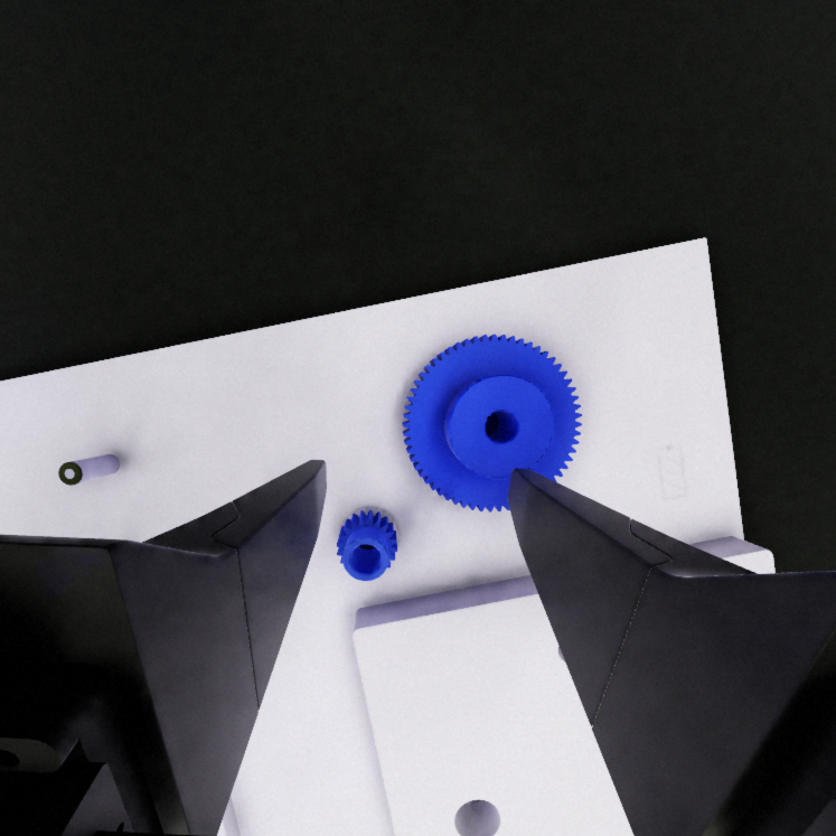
From the jaws, how far left or right is the small blue gear at (x=377, y=529)? Report lengths in metres.
left: 0.012 m

Is the tool tip left of the large blue gear at (x=450, y=439)?
yes

Verify: TCP axis passes within 0.051 m of point (x=447, y=216).
no

What is the forward (approach-axis) distance from the jaw tips to the small blue gear at (x=377, y=529)? Report lengths in metres.
0.016 m

